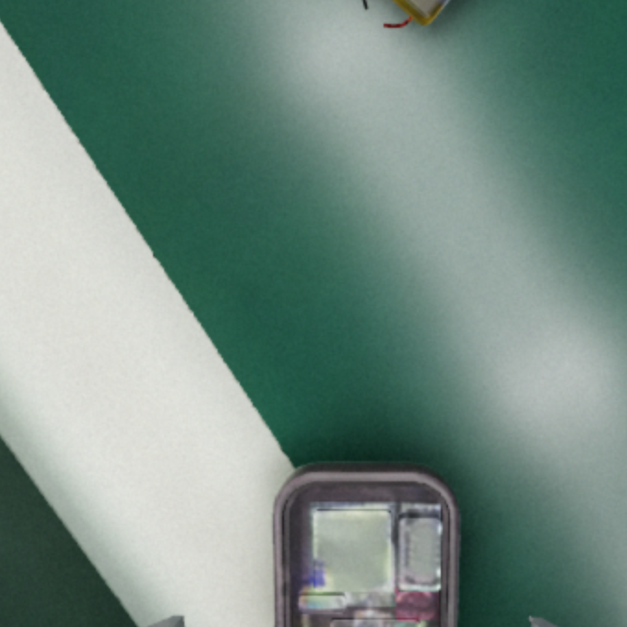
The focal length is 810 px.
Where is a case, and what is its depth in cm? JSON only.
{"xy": [388, 613], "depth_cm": 15.9}
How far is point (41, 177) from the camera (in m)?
0.150
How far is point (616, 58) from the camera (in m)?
0.144
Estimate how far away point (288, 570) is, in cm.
15.5
